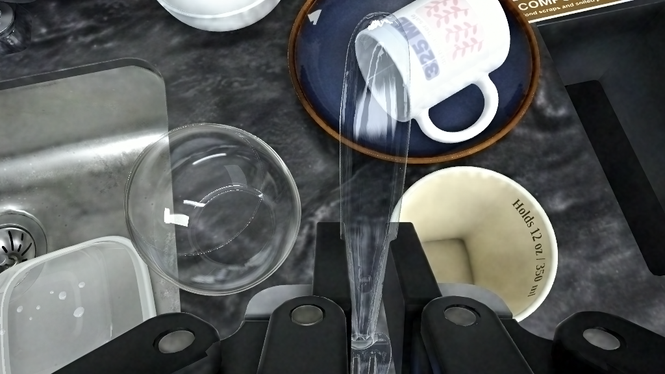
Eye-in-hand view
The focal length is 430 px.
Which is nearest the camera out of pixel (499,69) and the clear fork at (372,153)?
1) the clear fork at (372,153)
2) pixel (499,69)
1) the clear fork at (372,153)
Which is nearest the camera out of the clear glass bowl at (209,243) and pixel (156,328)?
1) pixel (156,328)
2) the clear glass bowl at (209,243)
1) pixel (156,328)
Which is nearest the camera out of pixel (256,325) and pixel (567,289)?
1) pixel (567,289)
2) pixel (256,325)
2) pixel (256,325)
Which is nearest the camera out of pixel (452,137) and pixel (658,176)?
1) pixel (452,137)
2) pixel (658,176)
1) pixel (452,137)
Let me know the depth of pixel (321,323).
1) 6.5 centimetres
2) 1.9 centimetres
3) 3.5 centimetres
1) 6.5 centimetres
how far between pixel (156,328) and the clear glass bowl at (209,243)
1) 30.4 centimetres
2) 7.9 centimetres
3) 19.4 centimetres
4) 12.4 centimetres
1) 30.4 centimetres
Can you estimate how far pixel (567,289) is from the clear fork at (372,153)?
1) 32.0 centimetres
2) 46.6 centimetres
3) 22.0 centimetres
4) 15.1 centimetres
1) 32.0 centimetres
